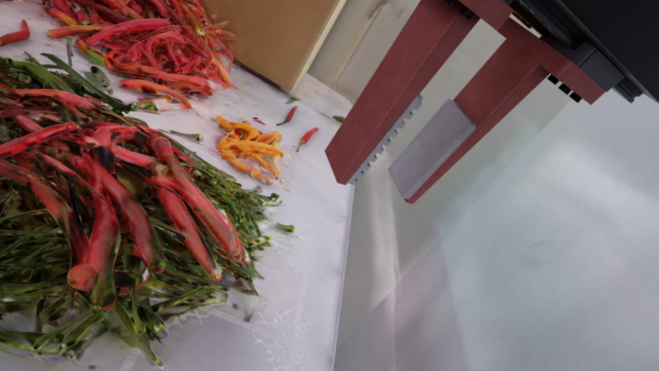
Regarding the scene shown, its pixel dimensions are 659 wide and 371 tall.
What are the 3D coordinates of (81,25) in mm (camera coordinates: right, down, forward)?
(-249, -161, 394)

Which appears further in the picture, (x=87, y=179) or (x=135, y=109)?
(x=135, y=109)

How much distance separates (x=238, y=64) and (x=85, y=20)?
0.215 metres

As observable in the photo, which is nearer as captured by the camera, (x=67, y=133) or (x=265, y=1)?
(x=67, y=133)

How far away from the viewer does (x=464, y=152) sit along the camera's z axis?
14.9cm

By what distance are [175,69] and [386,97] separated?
14.50 inches

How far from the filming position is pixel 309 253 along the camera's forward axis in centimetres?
33.5

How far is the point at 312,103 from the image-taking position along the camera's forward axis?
0.636 metres

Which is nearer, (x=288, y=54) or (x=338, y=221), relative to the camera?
(x=338, y=221)

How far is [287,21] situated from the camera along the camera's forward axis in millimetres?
551

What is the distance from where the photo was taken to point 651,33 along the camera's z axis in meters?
0.114

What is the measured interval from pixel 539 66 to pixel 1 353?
9.64 inches

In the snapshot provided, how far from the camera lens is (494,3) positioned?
3.80 inches

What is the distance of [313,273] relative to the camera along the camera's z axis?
1.044 feet

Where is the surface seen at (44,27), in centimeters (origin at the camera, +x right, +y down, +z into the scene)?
(-28.2, -15.7, 38.8)

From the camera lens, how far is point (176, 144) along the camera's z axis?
30.5cm
